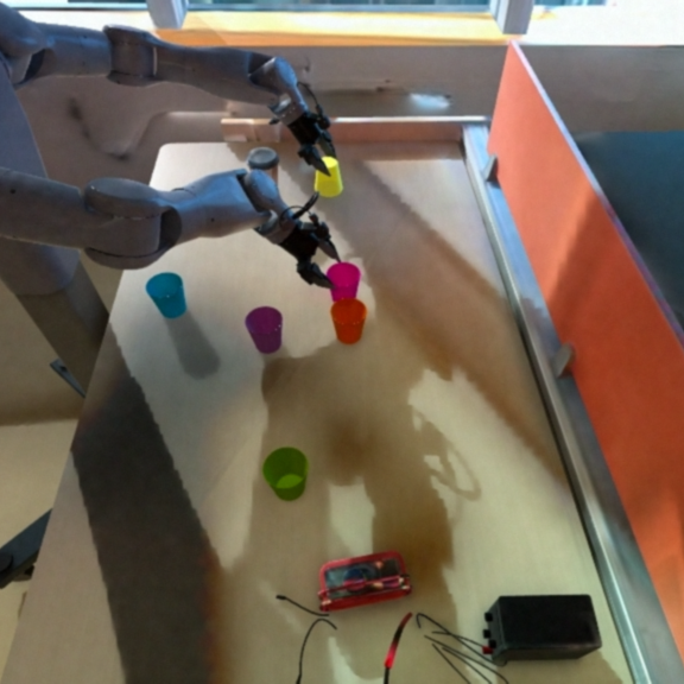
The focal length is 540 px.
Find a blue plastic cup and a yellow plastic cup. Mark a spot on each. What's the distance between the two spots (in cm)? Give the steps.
Blue plastic cup: pixel (165, 284), depth ≈ 120.5 cm
Yellow plastic cup: pixel (322, 182), depth ≈ 144.2 cm
Gap in the image plane ≈ 44.0 cm
Depth gap = 144.2 − 120.5 = 23.7 cm
Total distance = √(gap in the image plane² + depth gap²) = √(44.0² + 23.7²) = 50.0 cm
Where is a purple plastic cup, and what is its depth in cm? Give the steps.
Pixel: (260, 322)
Edge pixels: (263, 306), (263, 352)
Size in pixels = 352 − 306 = 46 px
Actual size ≈ 9.8 cm
Depth = focal length × actual size / size in pixels = 540 × 9.8 / 46 = 115.0 cm
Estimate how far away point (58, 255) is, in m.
1.04
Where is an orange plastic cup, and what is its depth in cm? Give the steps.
Pixel: (342, 310)
Edge pixels: (348, 298), (348, 344)
Size in pixels = 344 − 298 = 46 px
Actual size ≈ 9.9 cm
Depth = focal length × actual size / size in pixels = 540 × 9.9 / 46 = 116.2 cm
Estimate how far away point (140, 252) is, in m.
0.78
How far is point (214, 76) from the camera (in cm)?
121.6
